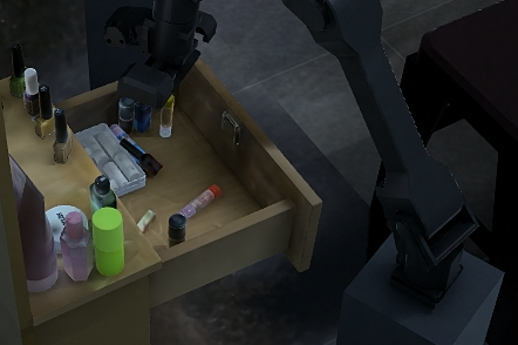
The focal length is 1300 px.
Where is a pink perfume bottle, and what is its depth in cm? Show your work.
Position in the image: (72, 251)
Opposite edges: (62, 253), (92, 253)
Span in the image = 92 − 62 = 30 px
Actual span ≈ 3.5 cm
Depth = focal length × actual span / span in the image = 1300 × 3.5 / 30 = 151.7 cm
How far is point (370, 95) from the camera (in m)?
1.403
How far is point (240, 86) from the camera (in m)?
2.666
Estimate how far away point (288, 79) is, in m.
2.683
